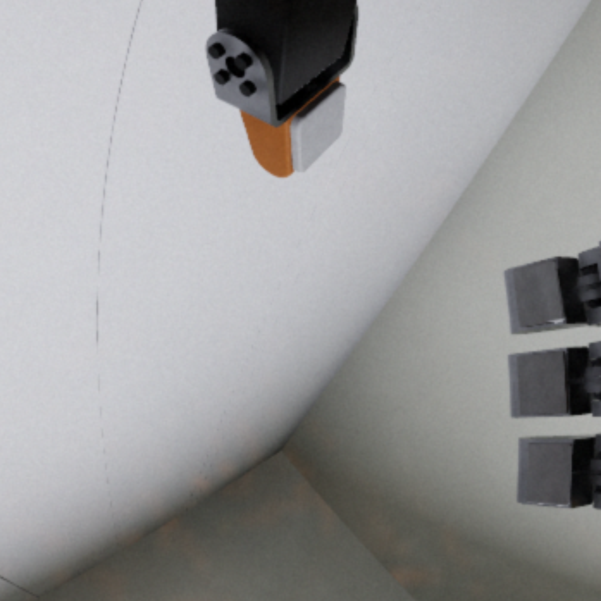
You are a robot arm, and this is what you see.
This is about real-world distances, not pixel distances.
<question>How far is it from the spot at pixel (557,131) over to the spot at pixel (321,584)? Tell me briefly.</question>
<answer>Around 1580 millimetres, point to point.</answer>
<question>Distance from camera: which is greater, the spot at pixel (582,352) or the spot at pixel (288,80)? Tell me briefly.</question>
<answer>The spot at pixel (582,352) is further away.</answer>
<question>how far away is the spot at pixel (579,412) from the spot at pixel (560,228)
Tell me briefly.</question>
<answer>roughly 756 millimetres</answer>
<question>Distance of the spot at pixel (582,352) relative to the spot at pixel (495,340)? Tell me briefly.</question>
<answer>Around 841 millimetres, point to point.</answer>
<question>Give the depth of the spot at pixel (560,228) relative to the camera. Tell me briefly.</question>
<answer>Approximately 748 millimetres.</answer>
